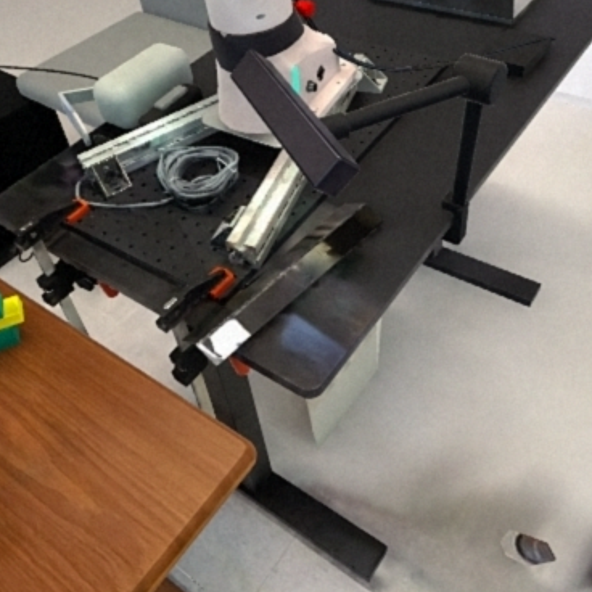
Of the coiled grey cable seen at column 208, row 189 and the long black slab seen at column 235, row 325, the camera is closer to the long black slab.
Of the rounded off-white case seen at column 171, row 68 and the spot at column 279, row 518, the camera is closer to the rounded off-white case seen at column 171, row 68.
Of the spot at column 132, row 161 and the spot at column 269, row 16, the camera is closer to the spot at column 269, row 16.
